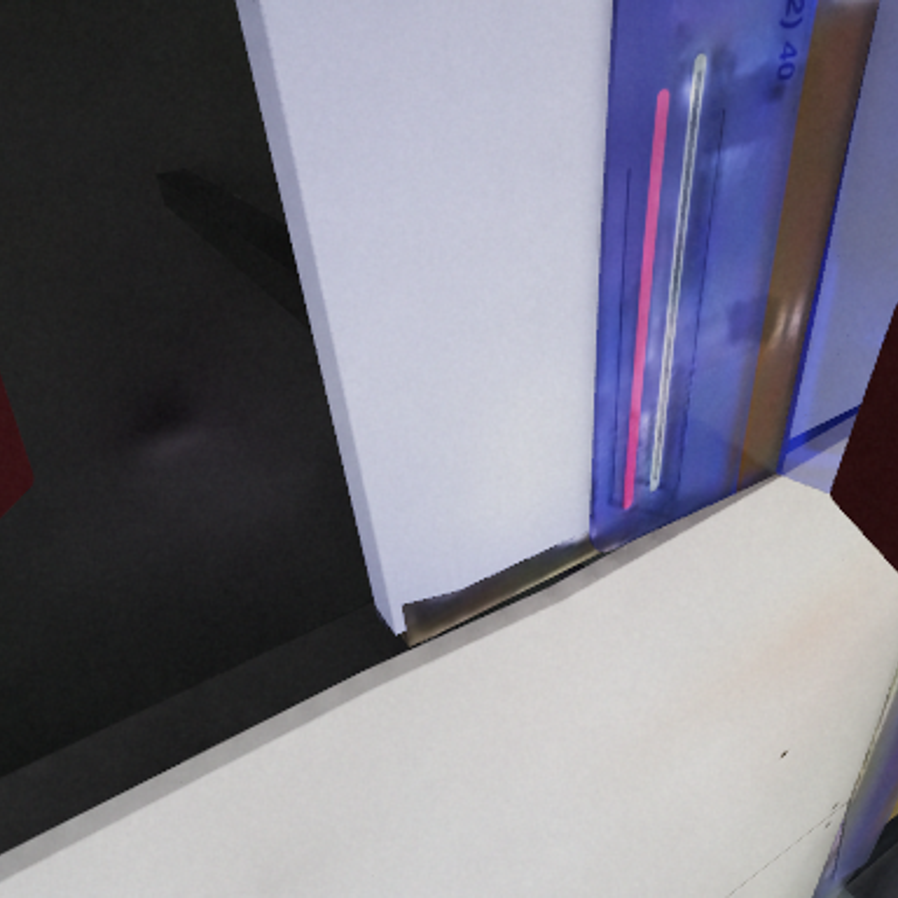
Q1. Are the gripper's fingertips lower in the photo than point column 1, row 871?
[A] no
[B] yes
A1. [A] no

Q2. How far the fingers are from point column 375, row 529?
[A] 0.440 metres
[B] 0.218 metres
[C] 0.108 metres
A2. [B] 0.218 metres

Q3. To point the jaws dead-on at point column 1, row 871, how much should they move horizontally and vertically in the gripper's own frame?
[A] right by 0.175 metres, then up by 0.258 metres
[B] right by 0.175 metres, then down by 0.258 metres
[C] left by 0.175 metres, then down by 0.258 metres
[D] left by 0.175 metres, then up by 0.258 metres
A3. [C] left by 0.175 metres, then down by 0.258 metres

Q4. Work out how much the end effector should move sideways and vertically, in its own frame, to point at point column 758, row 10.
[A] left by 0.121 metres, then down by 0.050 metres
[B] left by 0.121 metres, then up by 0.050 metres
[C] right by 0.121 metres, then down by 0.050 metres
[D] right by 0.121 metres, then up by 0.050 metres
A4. [D] right by 0.121 metres, then up by 0.050 metres

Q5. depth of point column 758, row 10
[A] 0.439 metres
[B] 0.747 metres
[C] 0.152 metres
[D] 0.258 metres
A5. [D] 0.258 metres

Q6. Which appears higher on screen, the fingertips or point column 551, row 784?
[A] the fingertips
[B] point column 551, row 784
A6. [A] the fingertips

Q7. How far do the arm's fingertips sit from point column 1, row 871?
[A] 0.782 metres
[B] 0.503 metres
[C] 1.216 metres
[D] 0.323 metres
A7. [D] 0.323 metres

